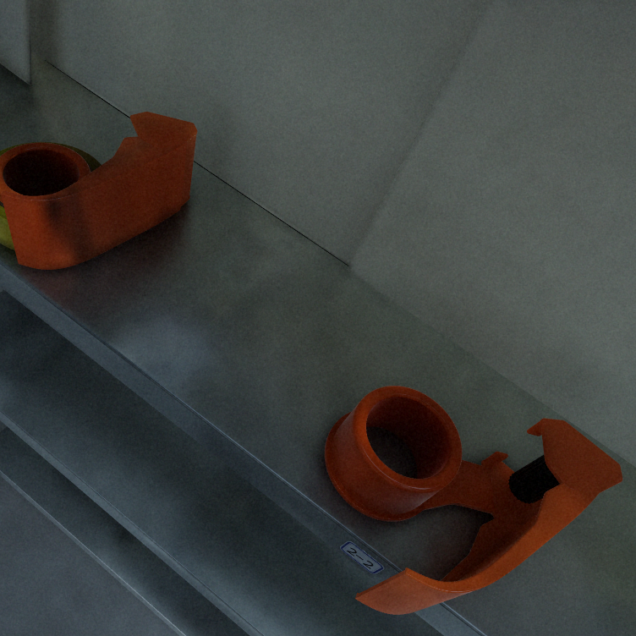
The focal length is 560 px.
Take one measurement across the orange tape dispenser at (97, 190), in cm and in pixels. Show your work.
Actual size ≈ 15.4 cm
Opposite edges: (6, 216), (192, 165)
Size in the image = √((192 - 6)² + (216 - 165)²) = 193 px
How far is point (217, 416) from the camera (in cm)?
38.4
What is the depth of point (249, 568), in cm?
70.5
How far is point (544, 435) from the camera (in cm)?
33.6
